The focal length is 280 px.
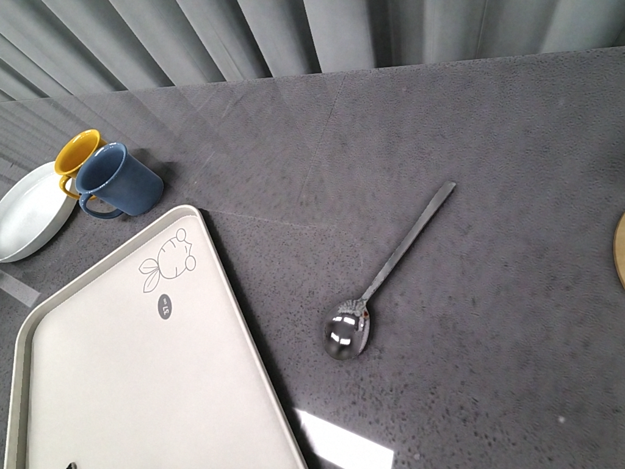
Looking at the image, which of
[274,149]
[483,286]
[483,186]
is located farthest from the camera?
[274,149]

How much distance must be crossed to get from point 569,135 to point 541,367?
0.191 meters

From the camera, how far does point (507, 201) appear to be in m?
0.228

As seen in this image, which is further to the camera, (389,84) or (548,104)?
(389,84)

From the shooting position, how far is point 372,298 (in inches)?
9.00

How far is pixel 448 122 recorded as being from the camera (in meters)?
0.278

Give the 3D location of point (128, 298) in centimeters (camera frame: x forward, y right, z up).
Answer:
(31.1, -20.6, -7.2)

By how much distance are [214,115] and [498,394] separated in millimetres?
453

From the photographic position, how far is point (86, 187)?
335mm

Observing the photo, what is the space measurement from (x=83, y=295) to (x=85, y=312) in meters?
0.025

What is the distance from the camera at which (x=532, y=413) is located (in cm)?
16.9

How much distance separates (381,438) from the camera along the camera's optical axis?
18.7 cm

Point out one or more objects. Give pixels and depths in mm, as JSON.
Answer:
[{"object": "metal spoon", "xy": [352, 338], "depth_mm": 208}, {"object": "yellow mug", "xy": [66, 160], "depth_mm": 383}, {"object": "blue mug", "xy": [108, 172], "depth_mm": 368}]

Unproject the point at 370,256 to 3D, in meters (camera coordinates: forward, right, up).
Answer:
(0.245, 0.051, -0.019)

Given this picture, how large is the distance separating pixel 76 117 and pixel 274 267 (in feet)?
1.995

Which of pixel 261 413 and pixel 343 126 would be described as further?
pixel 343 126

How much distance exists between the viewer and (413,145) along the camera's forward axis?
28.0 cm

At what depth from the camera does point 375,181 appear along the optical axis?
0.277 meters
